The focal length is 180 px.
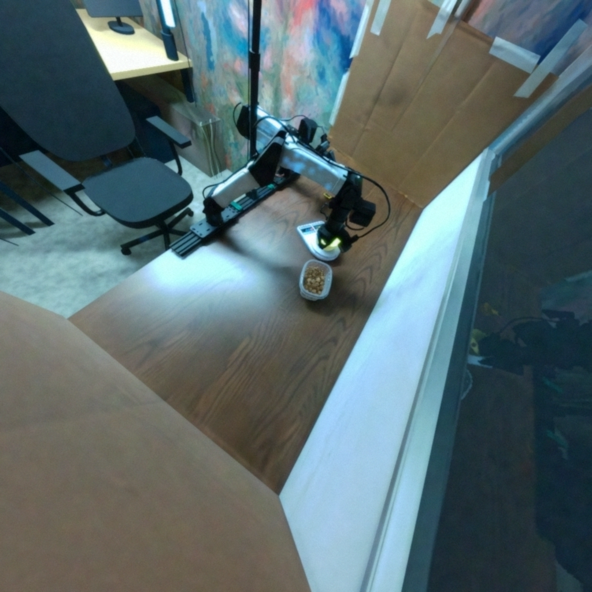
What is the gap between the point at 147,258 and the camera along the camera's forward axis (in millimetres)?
1426

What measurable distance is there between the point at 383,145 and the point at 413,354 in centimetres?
129.0

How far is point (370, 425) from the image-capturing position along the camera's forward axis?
1.242 feet

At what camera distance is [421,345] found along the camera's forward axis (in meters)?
0.40

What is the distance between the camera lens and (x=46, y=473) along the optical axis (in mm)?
166

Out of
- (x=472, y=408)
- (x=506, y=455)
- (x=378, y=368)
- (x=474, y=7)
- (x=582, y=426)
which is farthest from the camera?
(x=474, y=7)

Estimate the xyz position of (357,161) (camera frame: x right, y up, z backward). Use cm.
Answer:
(41.8, 91.6, -124.7)

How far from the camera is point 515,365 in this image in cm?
26.3

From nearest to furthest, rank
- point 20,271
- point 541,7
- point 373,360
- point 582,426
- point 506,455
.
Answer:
point 582,426 → point 506,455 → point 373,360 → point 541,7 → point 20,271

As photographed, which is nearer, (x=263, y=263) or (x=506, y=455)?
(x=506, y=455)

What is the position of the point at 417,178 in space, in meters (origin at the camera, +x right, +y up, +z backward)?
(0.745, 0.723, -1.130)

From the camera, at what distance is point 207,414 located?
0.54 metres

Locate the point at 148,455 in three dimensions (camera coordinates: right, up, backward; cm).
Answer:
(-22.4, -24.2, -28.0)

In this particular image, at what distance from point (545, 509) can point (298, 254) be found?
2.647ft

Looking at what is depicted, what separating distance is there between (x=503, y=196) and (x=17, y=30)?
5.982ft

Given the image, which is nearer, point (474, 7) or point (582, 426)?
point (582, 426)

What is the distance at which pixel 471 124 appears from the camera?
87.8 centimetres

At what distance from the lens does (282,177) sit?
98.1cm

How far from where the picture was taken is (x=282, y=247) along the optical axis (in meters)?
0.84

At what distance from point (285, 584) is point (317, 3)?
1.93 metres

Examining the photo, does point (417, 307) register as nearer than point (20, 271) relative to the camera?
Yes

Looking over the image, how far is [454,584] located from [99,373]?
24.91 inches

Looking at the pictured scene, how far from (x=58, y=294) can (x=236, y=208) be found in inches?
54.83
